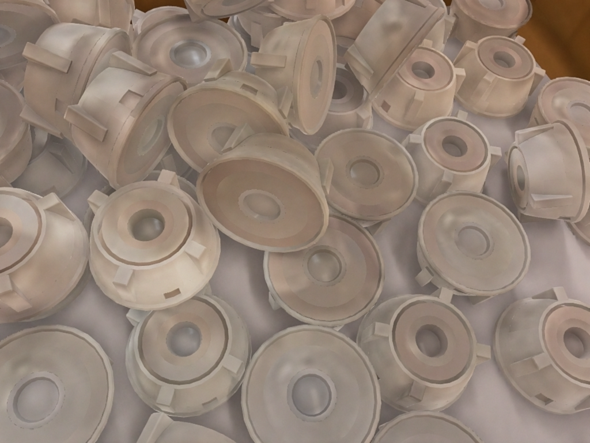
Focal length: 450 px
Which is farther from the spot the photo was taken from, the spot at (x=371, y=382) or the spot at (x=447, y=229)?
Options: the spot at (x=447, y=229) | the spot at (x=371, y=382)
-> the spot at (x=447, y=229)
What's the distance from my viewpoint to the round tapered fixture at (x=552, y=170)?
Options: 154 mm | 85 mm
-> 154 mm
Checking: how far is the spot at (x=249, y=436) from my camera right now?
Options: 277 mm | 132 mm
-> 132 mm
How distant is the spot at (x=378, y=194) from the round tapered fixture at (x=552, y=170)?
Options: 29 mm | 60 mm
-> 60 mm
